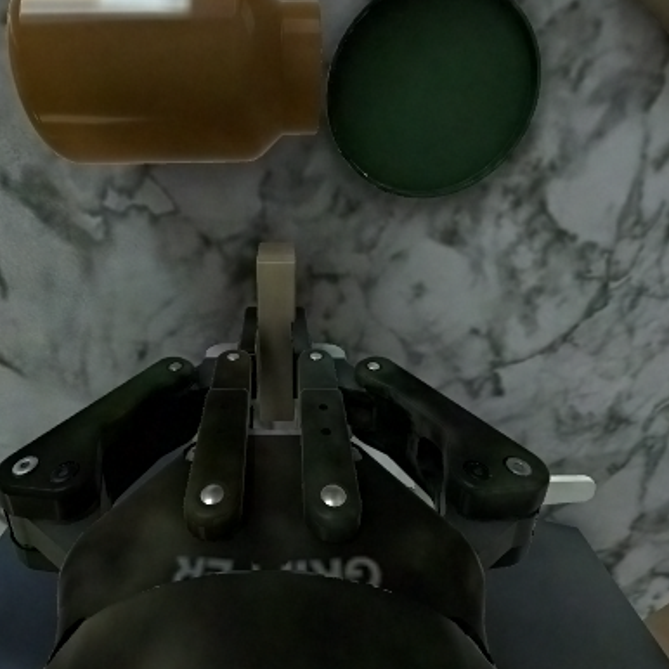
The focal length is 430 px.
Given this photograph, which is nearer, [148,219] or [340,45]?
[340,45]

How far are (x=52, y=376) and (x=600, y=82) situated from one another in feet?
0.972

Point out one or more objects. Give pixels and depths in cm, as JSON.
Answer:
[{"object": "green round lid", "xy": [474, 77], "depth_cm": 16.8}]

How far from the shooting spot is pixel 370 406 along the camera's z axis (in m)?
0.146

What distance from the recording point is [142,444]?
0.139 m

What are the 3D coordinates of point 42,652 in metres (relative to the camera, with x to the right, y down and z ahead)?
(-0.101, 0.103, 0.156)

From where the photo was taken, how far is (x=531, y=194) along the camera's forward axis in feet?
0.652

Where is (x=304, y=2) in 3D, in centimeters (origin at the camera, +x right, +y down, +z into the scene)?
(-1.0, -10.6, 11.6)

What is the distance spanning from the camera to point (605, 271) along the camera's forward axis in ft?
0.731

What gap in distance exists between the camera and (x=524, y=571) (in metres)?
0.266

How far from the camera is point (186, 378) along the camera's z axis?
13.4cm

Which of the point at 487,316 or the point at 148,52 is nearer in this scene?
the point at 148,52

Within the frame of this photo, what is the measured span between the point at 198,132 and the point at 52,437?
93 millimetres

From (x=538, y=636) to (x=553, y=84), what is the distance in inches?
9.58

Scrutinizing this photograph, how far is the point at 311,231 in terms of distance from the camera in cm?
19.6

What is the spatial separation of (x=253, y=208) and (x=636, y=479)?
270 mm

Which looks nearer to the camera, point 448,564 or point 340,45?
point 448,564

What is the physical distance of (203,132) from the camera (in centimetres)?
11.7
